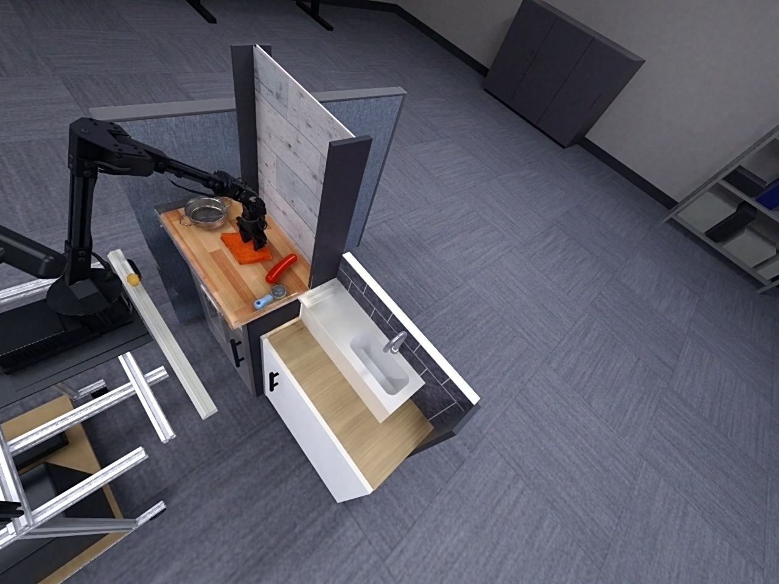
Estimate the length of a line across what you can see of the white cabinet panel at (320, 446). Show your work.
Actual size ≈ 45.3 cm
Edge pixels: (264, 365), (356, 497)
Apparent size = √((356 - 264)² + (497 - 365)²) = 161 px
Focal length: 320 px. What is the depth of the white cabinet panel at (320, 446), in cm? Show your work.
Distance from the camera = focal length · actual size / apparent size = 320 · 45.3 / 161 = 90.0 cm
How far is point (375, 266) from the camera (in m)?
1.75
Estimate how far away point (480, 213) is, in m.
2.36
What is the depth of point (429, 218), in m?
2.14
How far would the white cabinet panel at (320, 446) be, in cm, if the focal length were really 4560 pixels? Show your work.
Distance from the camera = focal length · actual size / apparent size = 4560 · 45.3 / 161 = 1283.0 cm
